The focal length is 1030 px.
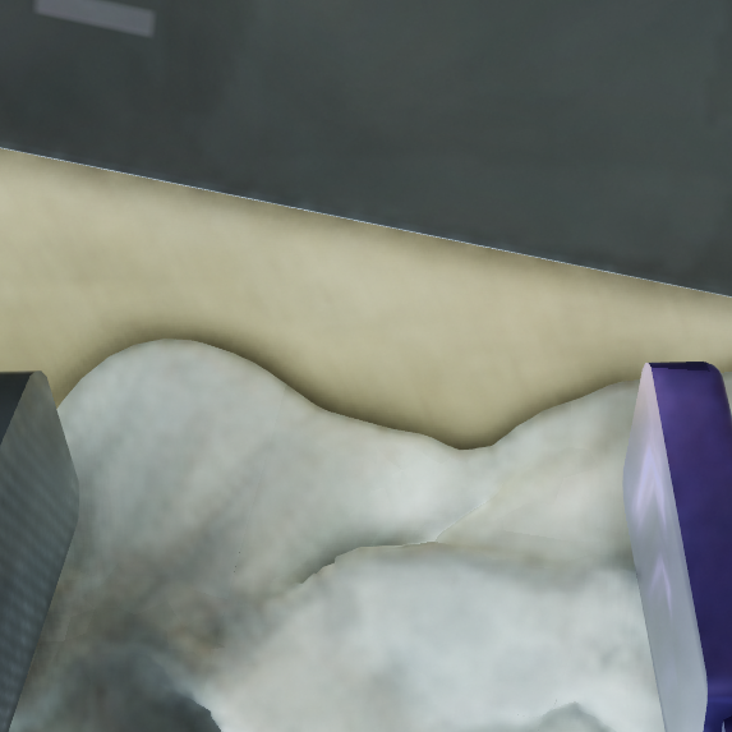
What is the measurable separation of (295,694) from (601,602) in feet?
0.125

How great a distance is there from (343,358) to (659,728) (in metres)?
0.066

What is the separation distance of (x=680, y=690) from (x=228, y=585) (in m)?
0.063

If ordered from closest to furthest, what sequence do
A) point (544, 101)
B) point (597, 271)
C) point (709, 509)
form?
1. point (709, 509)
2. point (544, 101)
3. point (597, 271)

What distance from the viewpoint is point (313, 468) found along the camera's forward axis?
14.4 cm

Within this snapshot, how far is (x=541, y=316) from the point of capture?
148mm

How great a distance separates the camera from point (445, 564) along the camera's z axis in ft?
0.417

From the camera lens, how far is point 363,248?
0.146 meters

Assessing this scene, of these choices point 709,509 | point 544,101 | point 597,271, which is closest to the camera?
point 709,509

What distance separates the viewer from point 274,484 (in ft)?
0.464

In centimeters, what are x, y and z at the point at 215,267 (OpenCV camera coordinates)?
(-2.1, -1.4, 14.8)

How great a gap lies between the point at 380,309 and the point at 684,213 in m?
0.045

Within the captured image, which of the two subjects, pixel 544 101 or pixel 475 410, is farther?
pixel 475 410

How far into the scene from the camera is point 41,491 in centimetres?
10.5

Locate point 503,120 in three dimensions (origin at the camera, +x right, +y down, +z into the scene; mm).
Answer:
(17, -30, 125)

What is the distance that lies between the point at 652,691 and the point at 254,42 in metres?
0.090

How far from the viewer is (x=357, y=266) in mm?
147

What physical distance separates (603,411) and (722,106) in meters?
0.046

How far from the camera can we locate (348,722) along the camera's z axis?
124 millimetres

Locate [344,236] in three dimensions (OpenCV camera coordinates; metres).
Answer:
(-0.003, -0.018, 0.145)

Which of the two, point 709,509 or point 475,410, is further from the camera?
point 475,410

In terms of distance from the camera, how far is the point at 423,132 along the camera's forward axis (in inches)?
4.96
